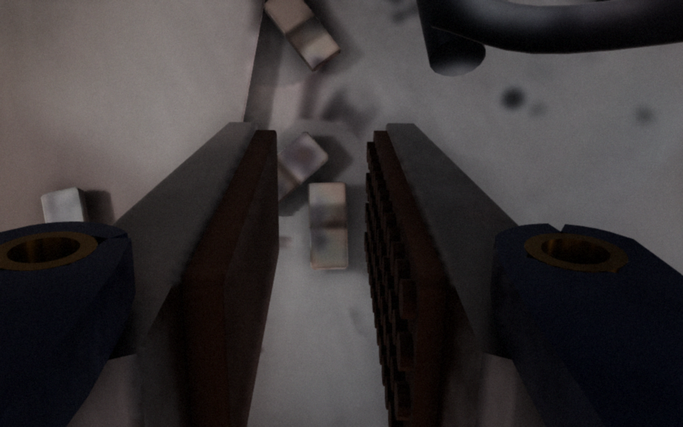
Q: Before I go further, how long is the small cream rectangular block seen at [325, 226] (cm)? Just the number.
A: 1.5
